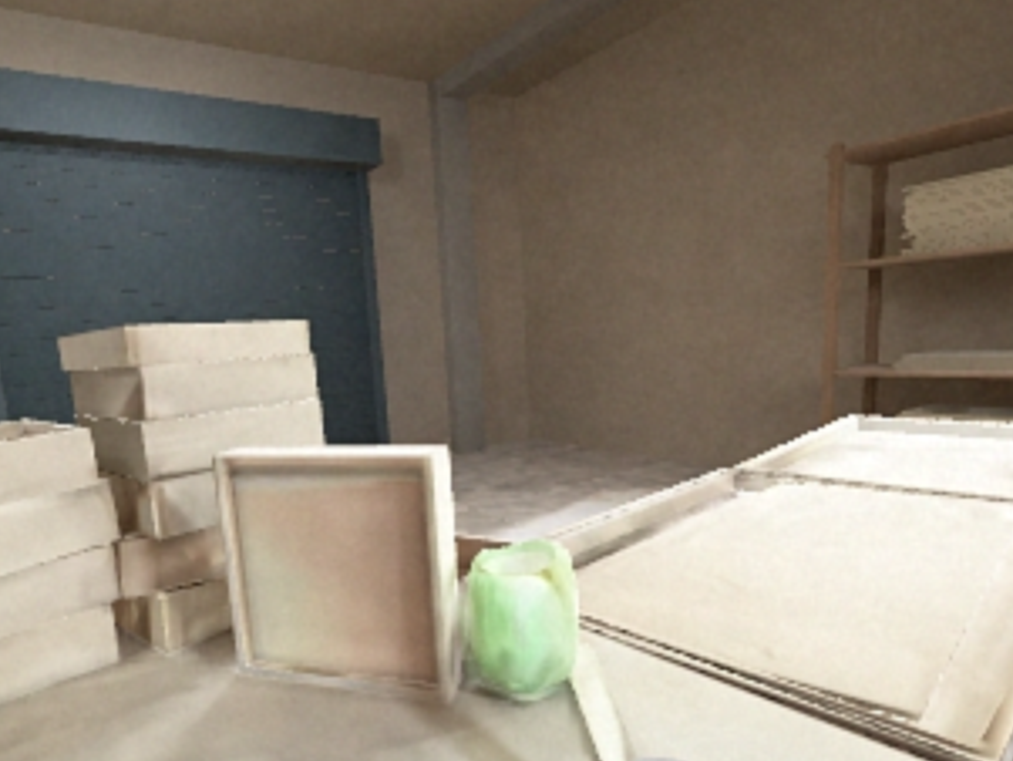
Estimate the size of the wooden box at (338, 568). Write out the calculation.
Real span ≈ 20.8 cm
Edges: (330, 448), (346, 686)
Span in pixels = √((346 − 330)² + (686 − 448)²) = 239 px
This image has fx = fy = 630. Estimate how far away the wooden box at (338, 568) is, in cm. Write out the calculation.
Distance from the camera = focal length × real span / span in pixels = 630 × 20.8 / 239 = 54.8 cm
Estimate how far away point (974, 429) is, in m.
1.454
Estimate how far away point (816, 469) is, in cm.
128.9
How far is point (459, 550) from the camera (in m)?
0.743
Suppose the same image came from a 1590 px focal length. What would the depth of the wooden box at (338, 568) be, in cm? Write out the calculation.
Distance from the camera = focal length × real span / span in pixels = 1590 × 20.8 / 239 = 138.4 cm
